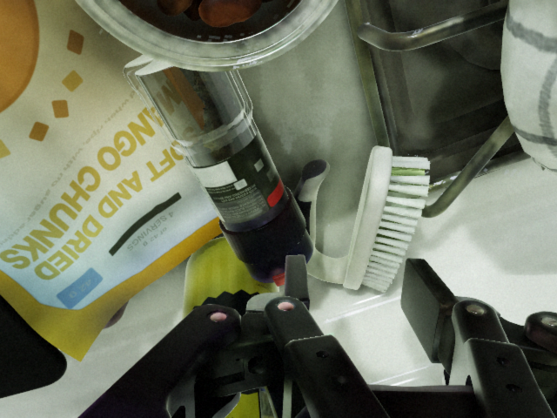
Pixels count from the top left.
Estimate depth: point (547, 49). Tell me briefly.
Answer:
It's roughly 128 millimeters from the lens.
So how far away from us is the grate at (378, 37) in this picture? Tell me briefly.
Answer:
I'd say 175 millimeters.
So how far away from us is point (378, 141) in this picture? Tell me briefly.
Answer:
Roughly 230 millimeters.
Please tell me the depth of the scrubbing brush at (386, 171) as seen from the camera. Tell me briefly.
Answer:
205 millimeters.
